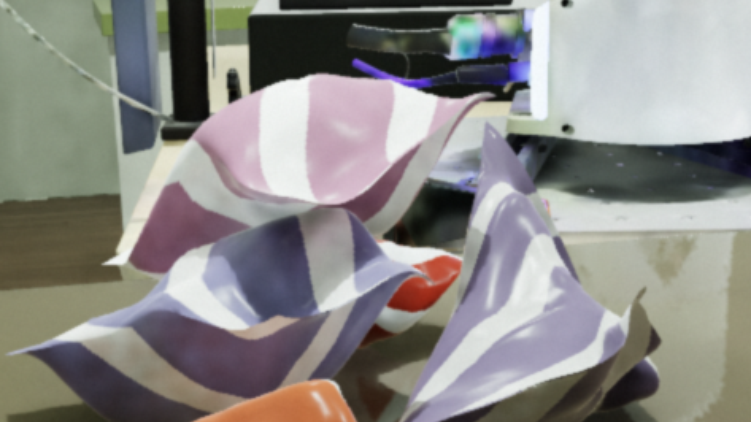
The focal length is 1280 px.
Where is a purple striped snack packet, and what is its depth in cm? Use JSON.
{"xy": [523, 335], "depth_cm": 29.3}
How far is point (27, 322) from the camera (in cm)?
41.9
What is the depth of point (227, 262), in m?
0.28
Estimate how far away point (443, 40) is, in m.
0.89
